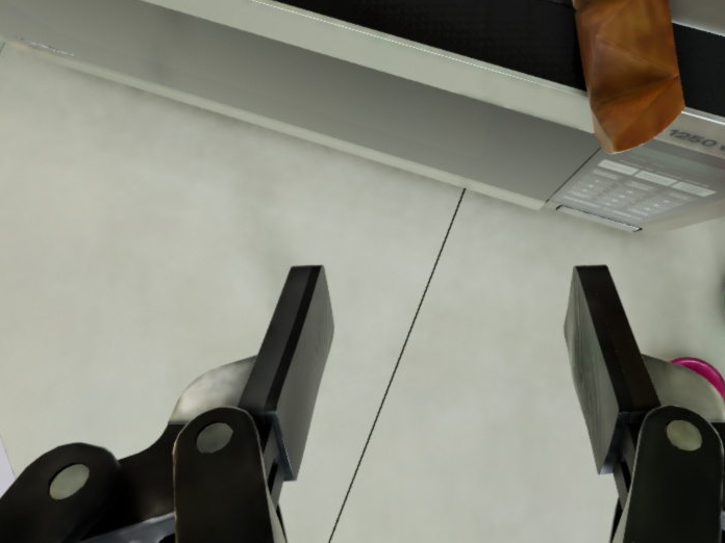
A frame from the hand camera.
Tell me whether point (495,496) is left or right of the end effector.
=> From what I can see, right.
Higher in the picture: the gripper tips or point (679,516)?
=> The gripper tips are higher in the picture.
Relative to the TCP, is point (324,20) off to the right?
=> no
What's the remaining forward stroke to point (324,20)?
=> Estimated 11.1 cm.
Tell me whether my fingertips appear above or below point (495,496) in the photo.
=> In the photo, the fingertips are above point (495,496).
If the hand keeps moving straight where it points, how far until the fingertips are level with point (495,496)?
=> 15.2 cm or so.
